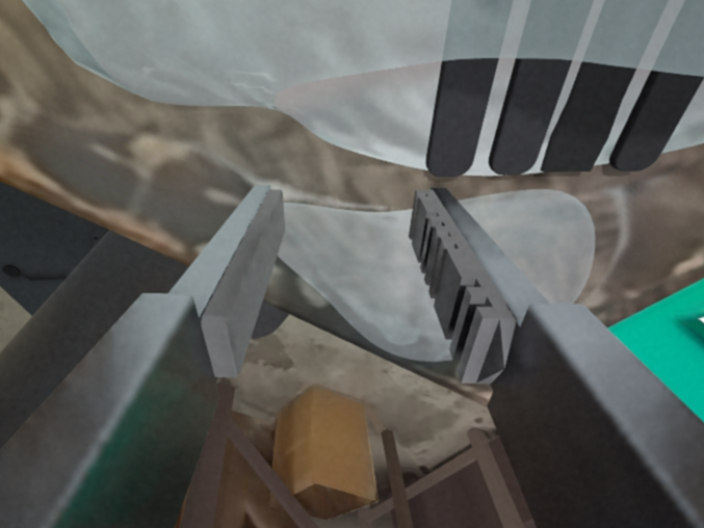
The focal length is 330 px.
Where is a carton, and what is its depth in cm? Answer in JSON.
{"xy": [339, 455], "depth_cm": 140.4}
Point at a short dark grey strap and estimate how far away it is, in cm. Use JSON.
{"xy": [454, 134], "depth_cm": 11.4}
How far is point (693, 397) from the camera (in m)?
0.148
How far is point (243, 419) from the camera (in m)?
1.672
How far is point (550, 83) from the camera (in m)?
0.106
